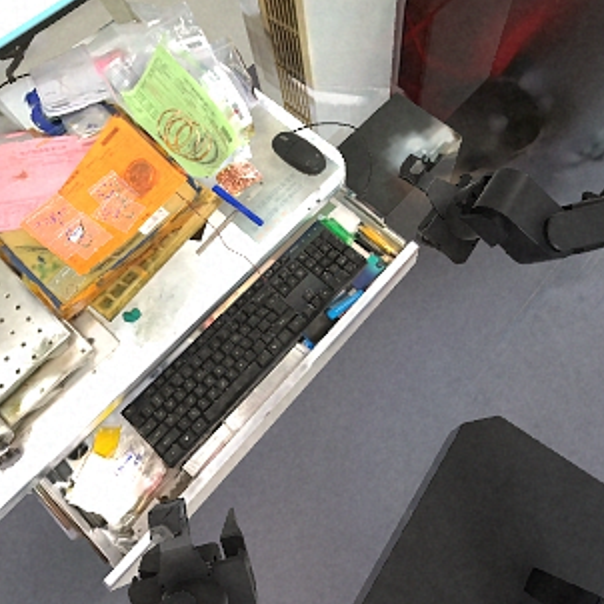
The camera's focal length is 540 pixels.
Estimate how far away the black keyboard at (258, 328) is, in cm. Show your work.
Real size ≈ 43.4 cm
Edge pixels: (146, 441), (345, 242)
Size in the image = √((345 - 146)² + (441 - 242)²) = 281 px
Depth = focal length · real size / size in the image = 540 · 43.4 / 281 = 83.4 cm
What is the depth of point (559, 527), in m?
1.171
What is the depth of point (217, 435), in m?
0.829
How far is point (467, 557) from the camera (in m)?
1.145
